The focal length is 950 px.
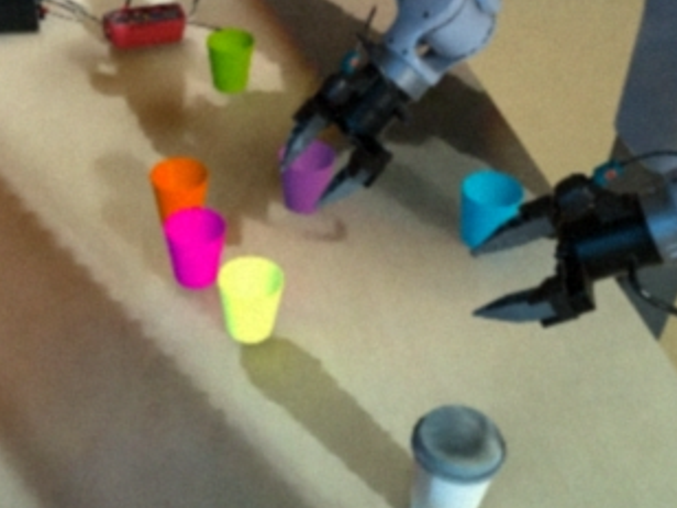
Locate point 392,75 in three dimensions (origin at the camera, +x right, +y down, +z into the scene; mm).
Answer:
(57, -197, 1084)

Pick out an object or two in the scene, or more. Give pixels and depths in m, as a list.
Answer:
- yellow plastic cup (242, 284): 1.144 m
- green plastic cup (229, 45): 1.565 m
- red pouch (170, 25): 1.637 m
- pink plastic cup (190, 243): 1.215 m
- coffee cup (460, 451): 0.870 m

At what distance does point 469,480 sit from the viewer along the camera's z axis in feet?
2.823

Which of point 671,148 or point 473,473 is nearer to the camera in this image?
point 473,473

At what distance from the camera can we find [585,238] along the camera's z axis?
872mm

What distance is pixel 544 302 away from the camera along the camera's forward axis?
0.867 m

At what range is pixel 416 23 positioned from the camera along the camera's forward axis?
106.7cm

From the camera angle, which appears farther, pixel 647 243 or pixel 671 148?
pixel 671 148

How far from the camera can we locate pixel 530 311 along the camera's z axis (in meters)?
0.879

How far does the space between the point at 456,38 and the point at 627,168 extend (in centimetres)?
34.2

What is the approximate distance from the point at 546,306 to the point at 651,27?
1.560 ft

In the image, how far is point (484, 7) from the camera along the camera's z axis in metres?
1.072

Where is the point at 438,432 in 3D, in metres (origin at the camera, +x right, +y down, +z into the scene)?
(0.089, 0.163, 0.885)

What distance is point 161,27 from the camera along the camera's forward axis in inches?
64.30

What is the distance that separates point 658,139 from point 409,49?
0.335 m

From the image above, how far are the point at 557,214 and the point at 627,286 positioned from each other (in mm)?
451

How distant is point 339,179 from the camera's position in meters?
1.098
